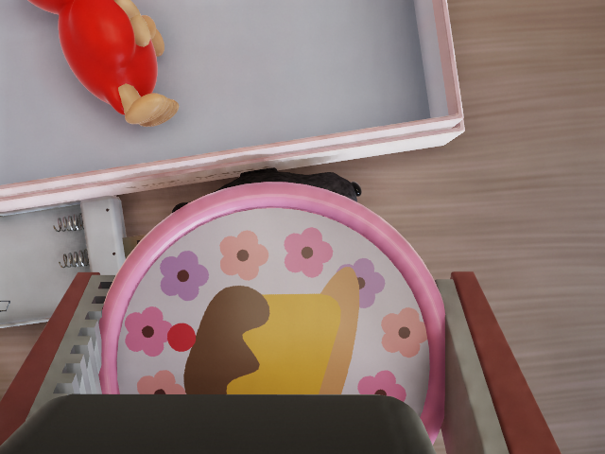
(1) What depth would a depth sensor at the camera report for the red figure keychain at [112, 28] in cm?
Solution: That's 25.2 cm.
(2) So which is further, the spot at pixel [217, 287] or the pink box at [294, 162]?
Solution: The pink box at [294, 162], I'd say.
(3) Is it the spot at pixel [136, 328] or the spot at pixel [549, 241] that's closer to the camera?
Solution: The closer one is the spot at pixel [136, 328].
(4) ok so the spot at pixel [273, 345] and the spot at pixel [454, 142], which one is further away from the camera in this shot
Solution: My answer is the spot at pixel [454, 142].
